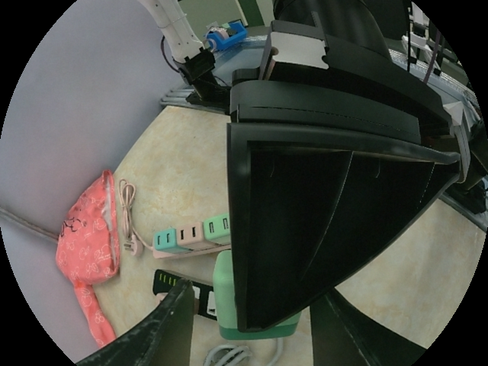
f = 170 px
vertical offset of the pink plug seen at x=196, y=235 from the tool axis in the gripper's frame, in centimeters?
The gripper should go 1.1 centimeters down.
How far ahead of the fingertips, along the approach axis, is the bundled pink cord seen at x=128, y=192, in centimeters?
About 30.9 centimeters along the axis.
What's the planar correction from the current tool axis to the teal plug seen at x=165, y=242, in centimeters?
Shift 10.8 centimeters left and 2.8 centimeters down.
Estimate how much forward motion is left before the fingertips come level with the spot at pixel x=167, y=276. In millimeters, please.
About 143 millimeters.
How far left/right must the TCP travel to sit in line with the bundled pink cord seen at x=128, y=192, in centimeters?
30.9 centimeters left, approximately.
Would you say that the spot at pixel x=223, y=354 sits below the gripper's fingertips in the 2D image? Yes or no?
Yes.
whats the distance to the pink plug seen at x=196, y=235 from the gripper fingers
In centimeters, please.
It measures 13.2 centimeters.
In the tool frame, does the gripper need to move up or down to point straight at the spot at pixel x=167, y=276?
Shift down.
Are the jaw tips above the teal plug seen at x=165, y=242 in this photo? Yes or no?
No.
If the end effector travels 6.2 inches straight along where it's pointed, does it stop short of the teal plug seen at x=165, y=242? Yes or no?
no
